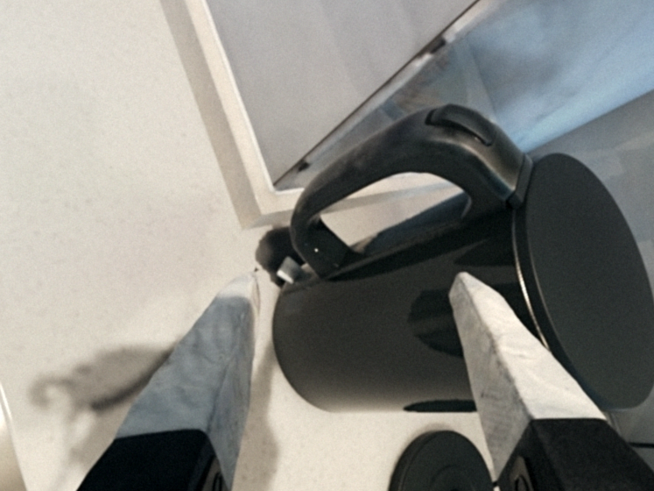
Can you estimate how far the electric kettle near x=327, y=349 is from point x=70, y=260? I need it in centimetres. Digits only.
17.6

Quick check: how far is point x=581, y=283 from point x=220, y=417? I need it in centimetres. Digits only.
17.1

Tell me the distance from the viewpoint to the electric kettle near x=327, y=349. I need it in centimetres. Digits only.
27.3

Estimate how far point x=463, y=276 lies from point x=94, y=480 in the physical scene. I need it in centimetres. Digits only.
9.7

